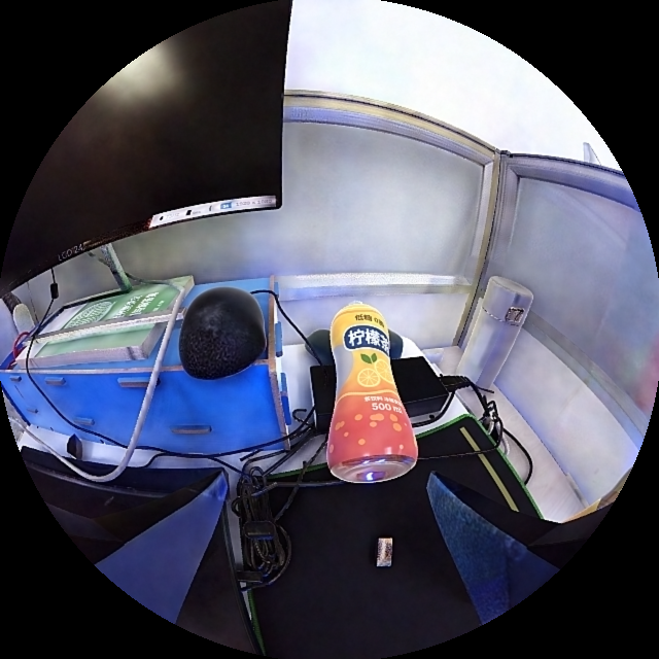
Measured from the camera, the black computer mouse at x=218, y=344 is 13 cm away.
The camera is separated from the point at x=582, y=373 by 19 cm.
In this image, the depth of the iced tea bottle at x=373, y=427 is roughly 14 cm.
